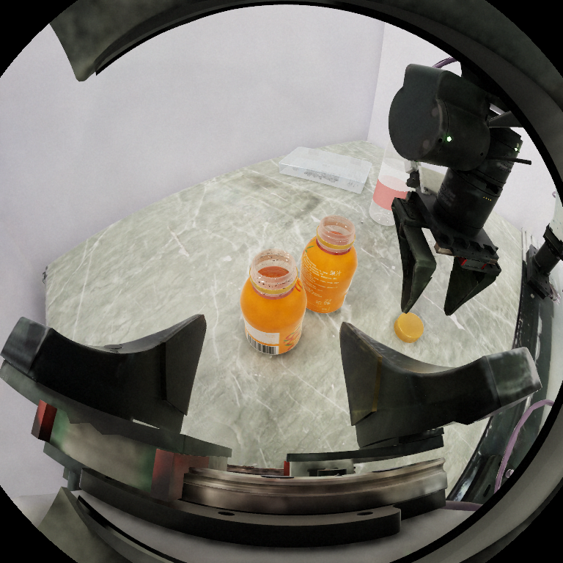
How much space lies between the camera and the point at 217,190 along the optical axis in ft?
1.61

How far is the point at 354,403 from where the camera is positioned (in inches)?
4.41

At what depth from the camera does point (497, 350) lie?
0.25m

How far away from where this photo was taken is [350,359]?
12.6 cm

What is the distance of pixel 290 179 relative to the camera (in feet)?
1.73

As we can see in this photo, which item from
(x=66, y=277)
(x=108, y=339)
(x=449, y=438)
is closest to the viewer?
(x=449, y=438)

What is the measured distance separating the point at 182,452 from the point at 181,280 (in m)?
0.33

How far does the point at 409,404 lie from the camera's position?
6.3cm

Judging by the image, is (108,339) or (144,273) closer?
(108,339)

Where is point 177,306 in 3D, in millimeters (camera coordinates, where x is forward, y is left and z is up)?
(296, 138, -34)

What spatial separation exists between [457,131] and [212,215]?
0.41 metres

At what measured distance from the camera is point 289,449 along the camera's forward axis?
19.3 cm

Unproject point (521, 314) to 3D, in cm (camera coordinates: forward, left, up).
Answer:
(29.1, -46.0, -6.3)

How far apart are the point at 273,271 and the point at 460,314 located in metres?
0.30

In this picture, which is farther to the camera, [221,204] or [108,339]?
[221,204]

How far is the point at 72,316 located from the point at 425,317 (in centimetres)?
53.2

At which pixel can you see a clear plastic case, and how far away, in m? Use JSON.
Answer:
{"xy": [305, 160], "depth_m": 0.540}

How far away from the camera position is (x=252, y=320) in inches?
8.24
